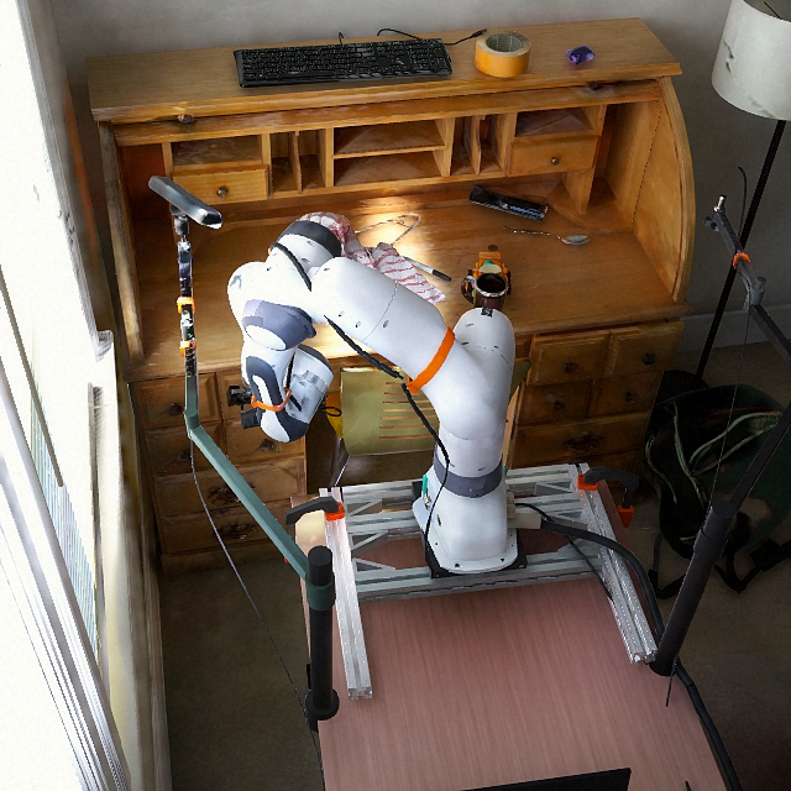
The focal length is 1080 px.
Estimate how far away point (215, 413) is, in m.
2.375
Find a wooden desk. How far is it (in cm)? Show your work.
Location: (203, 124)
Opposite edges: (114, 135), (661, 90)
Apparent size = sqrt((661 - 114)^2 + (135 - 90)^2) = 549 px
Physical size: about 117.6 cm
Distance from the camera = focal length * physical size / apparent size = 1080 * 117.6 / 549 = 231.3 cm
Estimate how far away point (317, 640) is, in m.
1.577
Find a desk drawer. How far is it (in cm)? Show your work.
Location: (586, 151)
Opposite edges: (508, 159), (597, 151)
Apparent size = sqrt((597 - 508)^2 + (159 - 151)^2) = 89 px
Physical size: about 21.6 cm
Distance from the camera = focal length * physical size / apparent size = 1080 * 21.6 / 89 = 262.1 cm
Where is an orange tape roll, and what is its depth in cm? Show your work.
Location: (512, 53)
Opposite edges: (476, 50), (530, 56)
Apparent size = sqrt((530 - 476)^2 + (56 - 50)^2) = 54 px
Physical size: about 11.5 cm
Distance from the camera = focal length * physical size / apparent size = 1080 * 11.5 / 54 = 230.0 cm
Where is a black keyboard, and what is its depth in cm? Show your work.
Location: (387, 56)
Opposite edges: (236, 63), (445, 50)
Apparent size = sqrt((445 - 236)^2 + (63 - 50)^2) = 209 px
Physical size: about 44.7 cm
Distance from the camera = focal length * physical size / apparent size = 1080 * 44.7 / 209 = 231.0 cm
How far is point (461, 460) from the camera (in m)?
1.806
